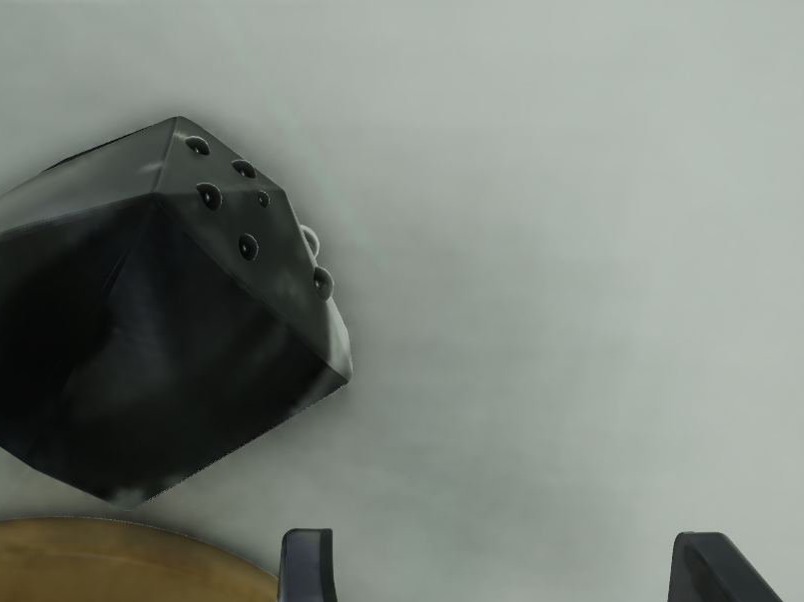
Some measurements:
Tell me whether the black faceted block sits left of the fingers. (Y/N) Y
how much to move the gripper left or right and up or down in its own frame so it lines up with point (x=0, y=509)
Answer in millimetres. left by 103 mm, down by 32 mm
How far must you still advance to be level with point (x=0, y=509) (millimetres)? 108 mm
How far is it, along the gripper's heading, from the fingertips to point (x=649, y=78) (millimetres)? 84 mm
